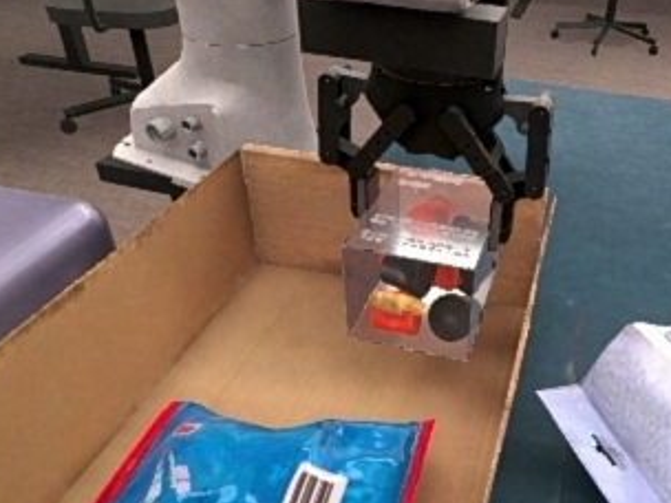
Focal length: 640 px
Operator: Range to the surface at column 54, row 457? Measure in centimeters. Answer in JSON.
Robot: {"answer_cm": 40.7}
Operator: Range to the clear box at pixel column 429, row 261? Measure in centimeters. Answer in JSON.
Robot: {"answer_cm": 37.5}
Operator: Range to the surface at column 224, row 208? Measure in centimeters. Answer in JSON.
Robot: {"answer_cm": 53.9}
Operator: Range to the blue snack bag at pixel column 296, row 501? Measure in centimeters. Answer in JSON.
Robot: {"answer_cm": 32.6}
